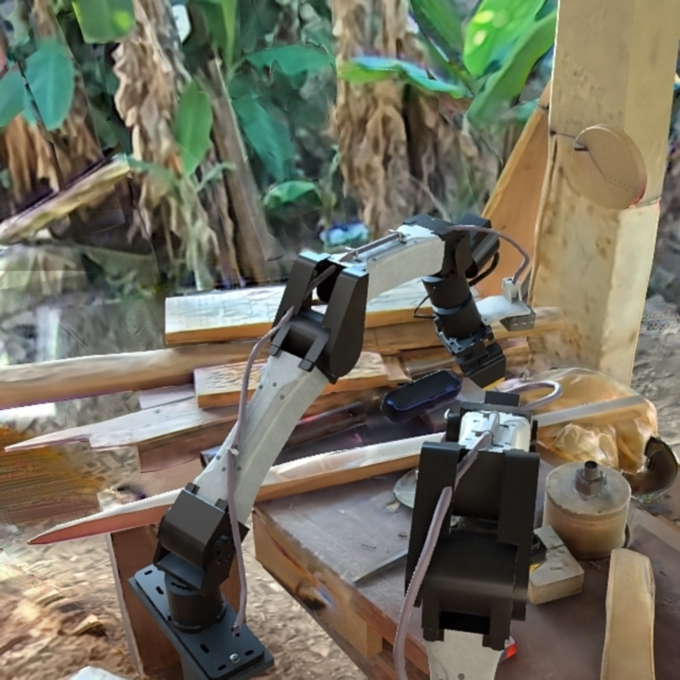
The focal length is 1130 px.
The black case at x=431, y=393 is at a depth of 5.2 ft.
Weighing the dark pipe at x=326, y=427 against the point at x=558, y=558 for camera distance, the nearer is the point at x=558, y=558.
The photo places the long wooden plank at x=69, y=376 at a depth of 5.3 ft.
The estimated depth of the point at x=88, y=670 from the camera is 7.2 ft.
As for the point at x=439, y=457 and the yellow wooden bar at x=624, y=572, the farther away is the yellow wooden bar at x=624, y=572.
